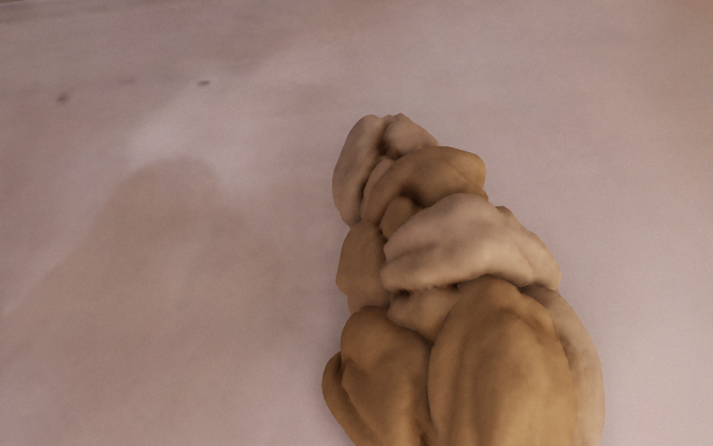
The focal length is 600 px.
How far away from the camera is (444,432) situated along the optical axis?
13.2 cm

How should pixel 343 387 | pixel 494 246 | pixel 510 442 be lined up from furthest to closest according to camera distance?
pixel 343 387 > pixel 494 246 > pixel 510 442

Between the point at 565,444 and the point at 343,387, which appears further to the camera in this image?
the point at 343,387

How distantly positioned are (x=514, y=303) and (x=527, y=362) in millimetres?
15

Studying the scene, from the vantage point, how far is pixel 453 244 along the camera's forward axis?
0.476ft

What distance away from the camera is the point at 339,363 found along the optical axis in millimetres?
173

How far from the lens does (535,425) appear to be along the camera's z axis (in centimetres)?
12.0

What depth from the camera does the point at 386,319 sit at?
15.9 cm

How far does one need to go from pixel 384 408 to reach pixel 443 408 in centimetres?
1.7

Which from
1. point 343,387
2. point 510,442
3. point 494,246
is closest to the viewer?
point 510,442

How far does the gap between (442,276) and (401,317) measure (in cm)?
1.8

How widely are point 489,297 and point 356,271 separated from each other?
0.158 feet

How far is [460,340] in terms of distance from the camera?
0.136 metres

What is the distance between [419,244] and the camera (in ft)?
0.501

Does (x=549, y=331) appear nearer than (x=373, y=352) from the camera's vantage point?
Yes

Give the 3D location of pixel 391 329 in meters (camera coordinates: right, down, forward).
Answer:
(0.009, 0.027, 0.155)

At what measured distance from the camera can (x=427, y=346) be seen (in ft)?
0.477

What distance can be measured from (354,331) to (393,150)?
2.50 inches

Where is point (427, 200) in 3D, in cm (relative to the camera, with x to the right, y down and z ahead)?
(2.0, -0.6, 16.9)

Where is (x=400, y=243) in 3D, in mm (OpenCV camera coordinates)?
(12, 5, 158)

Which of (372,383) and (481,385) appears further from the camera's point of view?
(372,383)

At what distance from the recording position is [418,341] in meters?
0.147
